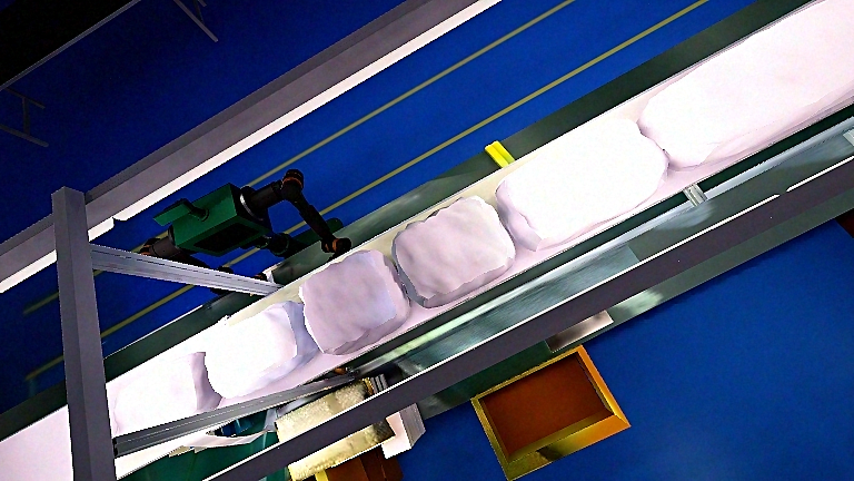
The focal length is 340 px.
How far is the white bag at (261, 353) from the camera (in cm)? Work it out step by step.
Real span ~ 25.1 cm
Edges: (244, 320), (276, 380)
Apparent span = sqrt((276 - 244)**2 + (380 - 320)**2) = 68 px
Depth = focal length * real span / apparent span = 340 * 25.1 / 68 = 125.5 cm
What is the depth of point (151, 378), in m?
1.299
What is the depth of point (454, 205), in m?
1.216
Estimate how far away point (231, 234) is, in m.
1.573
